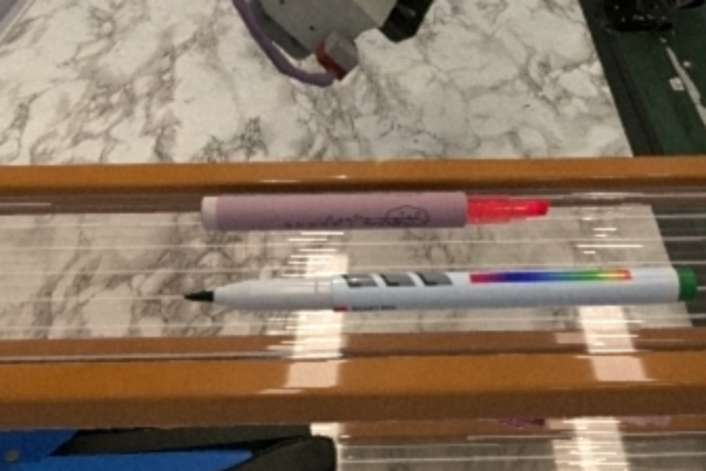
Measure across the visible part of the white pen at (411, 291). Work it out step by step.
Real size ~ 13.7 cm
Edges: (184, 297), (697, 285)
Apparent size = sqrt((697 - 184)**2 + (297 - 285)**2) = 513 px
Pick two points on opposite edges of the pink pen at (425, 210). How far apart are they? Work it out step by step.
Real size ~ 10.3 cm
Edges: (201, 214), (548, 208)
Apparent size = sqrt((548 - 201)**2 + (214 - 208)**2) = 347 px
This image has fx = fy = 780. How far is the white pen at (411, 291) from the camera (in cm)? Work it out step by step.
Distance = focal length * real size / apparent size = 780 * 13.7 / 513 = 20.8 cm
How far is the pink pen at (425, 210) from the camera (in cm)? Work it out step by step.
Distance = focal length * real size / apparent size = 780 * 10.3 / 347 = 23.2 cm
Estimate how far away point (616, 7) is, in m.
0.959
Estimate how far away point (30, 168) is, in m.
0.254
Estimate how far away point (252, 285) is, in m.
0.207
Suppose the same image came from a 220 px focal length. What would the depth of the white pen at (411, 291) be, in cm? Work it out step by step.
Distance = focal length * real size / apparent size = 220 * 13.7 / 513 = 5.9 cm
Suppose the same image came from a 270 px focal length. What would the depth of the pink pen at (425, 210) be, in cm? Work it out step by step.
Distance = focal length * real size / apparent size = 270 * 10.3 / 347 = 8.0 cm
